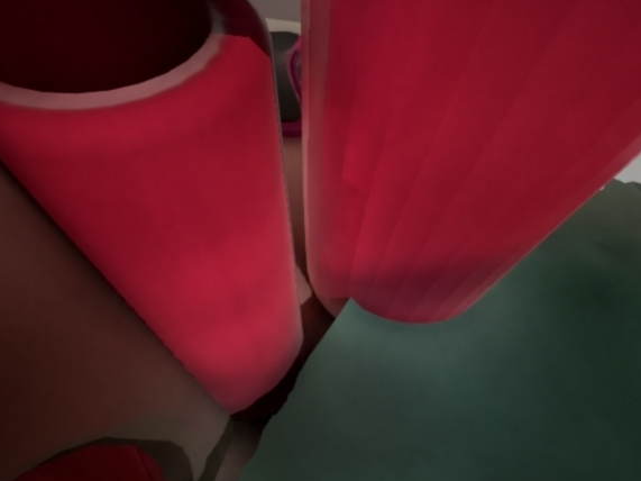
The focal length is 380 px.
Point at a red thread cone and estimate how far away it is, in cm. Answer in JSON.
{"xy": [103, 56], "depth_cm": 5.0}
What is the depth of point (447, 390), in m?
0.110
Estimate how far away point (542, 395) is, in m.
0.112
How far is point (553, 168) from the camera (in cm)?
6.2
